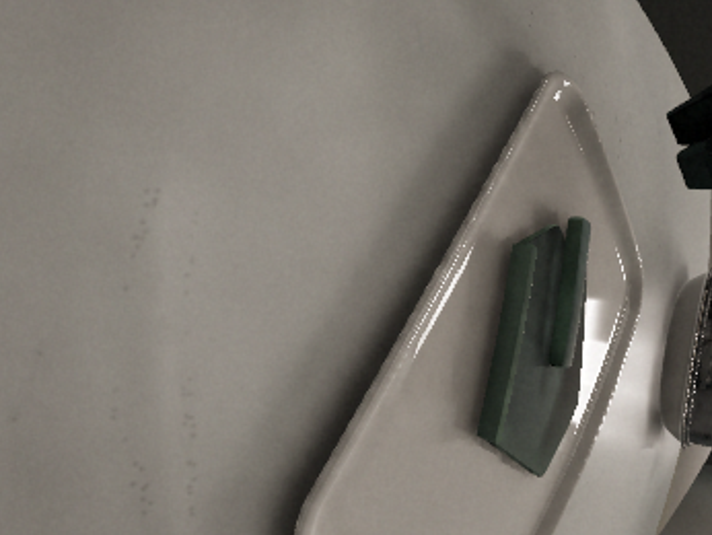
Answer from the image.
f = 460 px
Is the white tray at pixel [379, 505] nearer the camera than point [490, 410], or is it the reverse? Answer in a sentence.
Measured from the camera, the closer of the white tray at pixel [379, 505] and point [490, 410] is the white tray at pixel [379, 505].
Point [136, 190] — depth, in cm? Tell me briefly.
The camera sees point [136, 190] at a depth of 9.9 centimeters.
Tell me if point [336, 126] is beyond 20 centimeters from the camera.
no
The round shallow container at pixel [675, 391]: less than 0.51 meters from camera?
yes
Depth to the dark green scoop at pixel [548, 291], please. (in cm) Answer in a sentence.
The estimated depth of the dark green scoop at pixel [548, 291] from the camera is 20.0 centimeters.
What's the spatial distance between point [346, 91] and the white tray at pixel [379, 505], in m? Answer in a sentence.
The vector from point [346, 91] to the white tray at pixel [379, 505] has a length of 0.139 meters.
